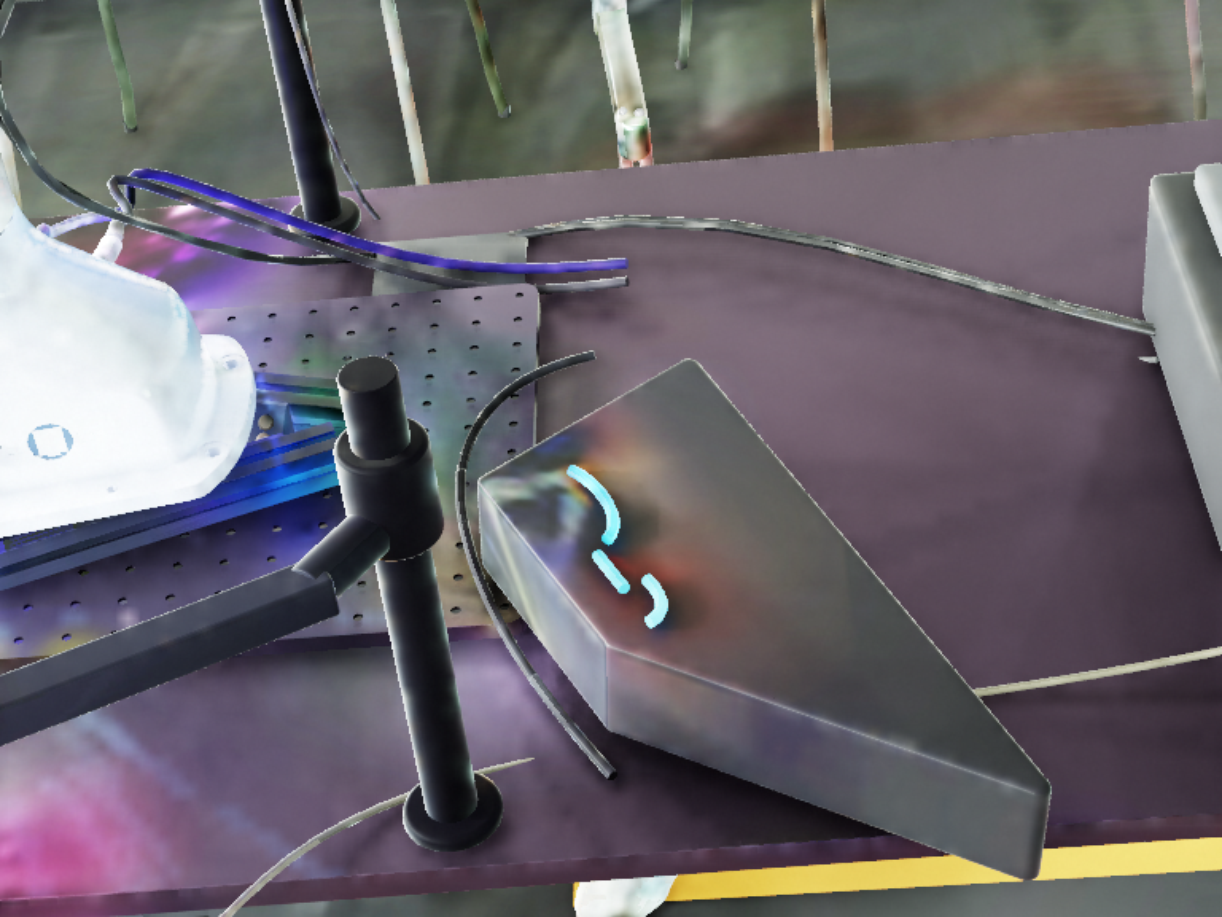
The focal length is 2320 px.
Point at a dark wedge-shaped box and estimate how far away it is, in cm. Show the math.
Pixel: (737, 616)
Edges: (668, 752), (878, 576)
Size in the image = √((878 − 668)² + (752 − 576)²) = 274 px
Physical size ≈ 13.1 cm
Depth = focal length × physical size ÷ size in the image = 2320 × 13.1 ÷ 274 = 110.9 cm
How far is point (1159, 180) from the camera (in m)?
1.293
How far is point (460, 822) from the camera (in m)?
1.084
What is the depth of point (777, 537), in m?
1.142
